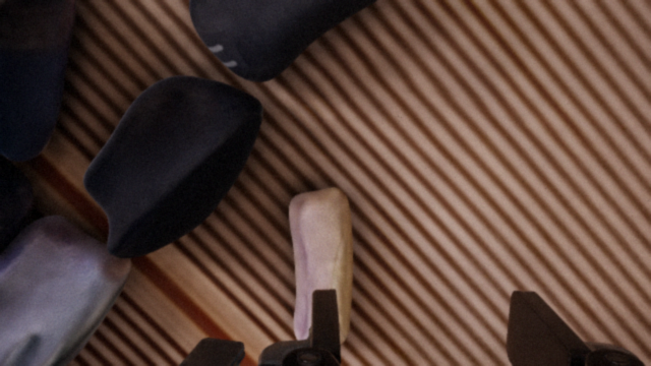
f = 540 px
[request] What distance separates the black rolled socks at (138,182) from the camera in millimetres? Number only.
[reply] 211
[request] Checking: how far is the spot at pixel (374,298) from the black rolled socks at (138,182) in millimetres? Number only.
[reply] 124
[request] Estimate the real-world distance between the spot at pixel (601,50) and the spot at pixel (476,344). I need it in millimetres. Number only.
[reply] 150
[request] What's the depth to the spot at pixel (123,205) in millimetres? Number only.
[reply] 214
